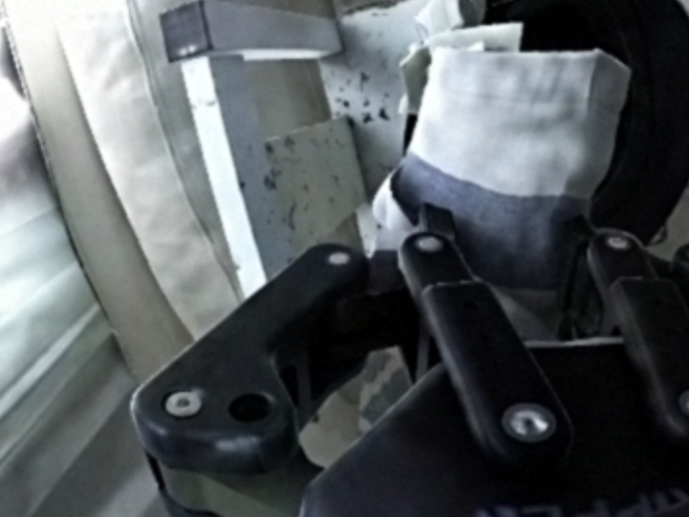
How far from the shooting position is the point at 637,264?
113mm

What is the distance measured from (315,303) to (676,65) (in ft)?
1.17

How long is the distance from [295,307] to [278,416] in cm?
2.7

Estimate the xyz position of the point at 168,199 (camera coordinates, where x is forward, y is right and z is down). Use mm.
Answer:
(564, -171, -54)

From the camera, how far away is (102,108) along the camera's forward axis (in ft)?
1.79

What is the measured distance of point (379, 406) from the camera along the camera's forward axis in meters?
0.77

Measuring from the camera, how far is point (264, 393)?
0.09 m

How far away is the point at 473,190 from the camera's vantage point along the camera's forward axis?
14.0 centimetres

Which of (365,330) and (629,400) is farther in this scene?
(365,330)

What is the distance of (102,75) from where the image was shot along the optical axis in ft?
1.74

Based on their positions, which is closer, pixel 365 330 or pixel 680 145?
pixel 365 330

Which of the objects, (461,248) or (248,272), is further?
(248,272)

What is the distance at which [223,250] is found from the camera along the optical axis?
588mm

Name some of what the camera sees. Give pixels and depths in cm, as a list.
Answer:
- striped towel [531,123]: 12.3 cm

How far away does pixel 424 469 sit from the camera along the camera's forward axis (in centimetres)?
7.4

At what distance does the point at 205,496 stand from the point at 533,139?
0.319 feet

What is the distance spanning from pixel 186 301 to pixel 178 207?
11.0 centimetres

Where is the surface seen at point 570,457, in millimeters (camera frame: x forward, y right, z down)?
(74, 30, 27)
